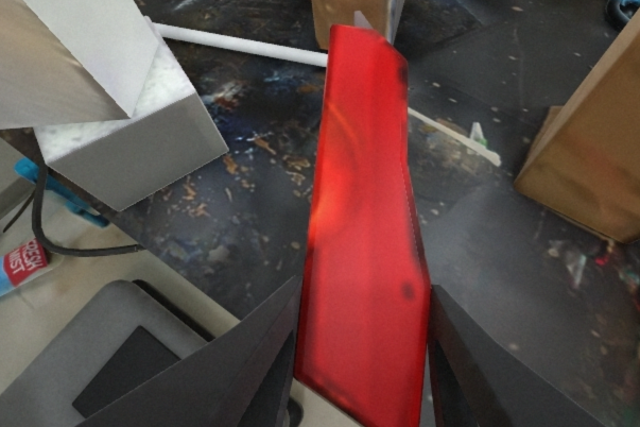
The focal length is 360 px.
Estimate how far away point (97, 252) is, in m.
0.240
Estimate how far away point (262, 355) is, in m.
0.070
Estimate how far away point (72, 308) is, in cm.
87.9
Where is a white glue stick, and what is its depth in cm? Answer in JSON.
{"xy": [266, 48], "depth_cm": 30.0}
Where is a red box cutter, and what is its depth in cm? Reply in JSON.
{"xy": [364, 370], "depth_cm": 9.4}
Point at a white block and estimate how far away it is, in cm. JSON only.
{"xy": [139, 149], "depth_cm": 20.9}
